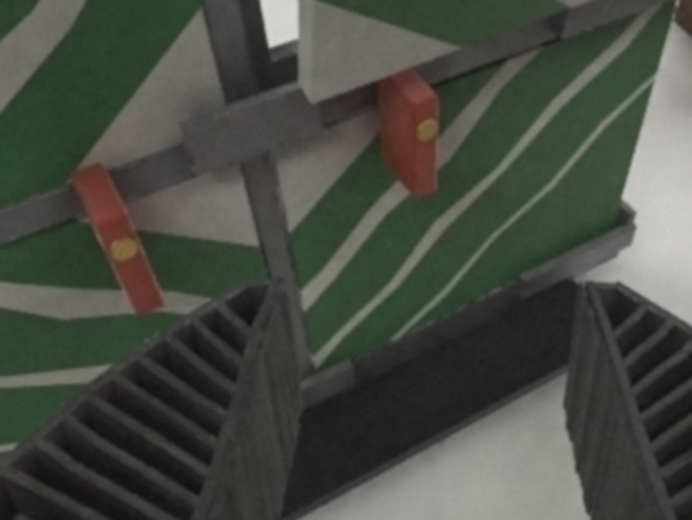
* **the spot at 455,137 rearward offset from the spot at 47,501 (centimetres):** 17.3
* **proximity winner the spot at 342,285 vs the spot at 246,215:** spot at 246,215
* **the spot at 22,335 depth value (centimetres):** 22.8
* **viewer distance to the spot at 184,69 (centimetres):** 19.6
